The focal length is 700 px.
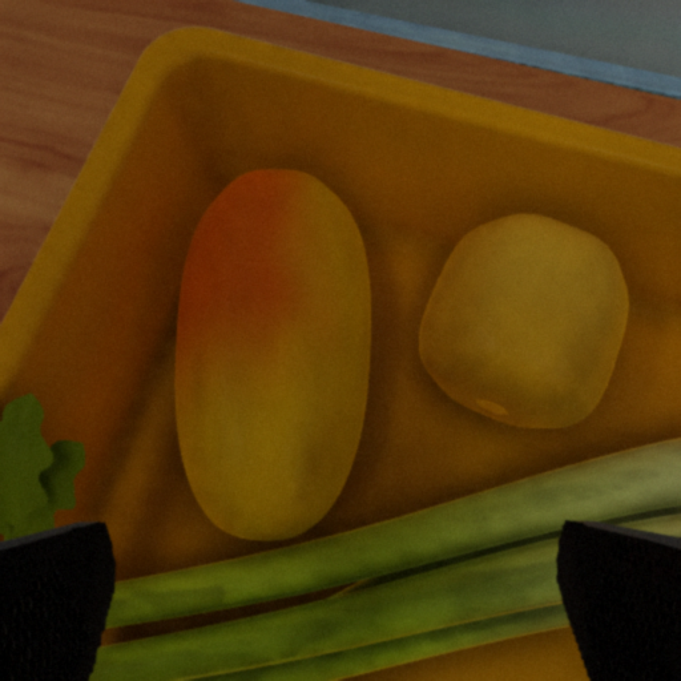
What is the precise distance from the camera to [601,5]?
0.300 m

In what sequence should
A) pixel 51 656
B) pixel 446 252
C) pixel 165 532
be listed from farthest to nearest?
pixel 446 252 → pixel 165 532 → pixel 51 656

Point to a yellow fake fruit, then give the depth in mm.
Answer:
[530,307], 198 mm

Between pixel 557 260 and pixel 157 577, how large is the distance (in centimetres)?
14.6

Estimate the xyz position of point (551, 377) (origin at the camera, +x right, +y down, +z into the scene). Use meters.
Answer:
(0.059, 0.010, 0.195)

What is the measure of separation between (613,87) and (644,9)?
0.120 ft

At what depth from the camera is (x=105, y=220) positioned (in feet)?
0.665

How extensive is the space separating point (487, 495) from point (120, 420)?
0.122 m

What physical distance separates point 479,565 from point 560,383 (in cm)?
5.6

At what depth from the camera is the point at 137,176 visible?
0.699 feet

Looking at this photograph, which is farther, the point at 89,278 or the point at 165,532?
the point at 165,532

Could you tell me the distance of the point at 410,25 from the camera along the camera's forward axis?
0.328m

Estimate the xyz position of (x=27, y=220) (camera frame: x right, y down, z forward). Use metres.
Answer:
(-0.121, -0.046, 0.268)

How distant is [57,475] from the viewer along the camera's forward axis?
168 millimetres

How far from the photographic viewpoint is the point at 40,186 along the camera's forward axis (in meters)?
0.273

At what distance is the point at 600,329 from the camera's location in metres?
0.201

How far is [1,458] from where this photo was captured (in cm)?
16.6

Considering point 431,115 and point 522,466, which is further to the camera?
point 522,466
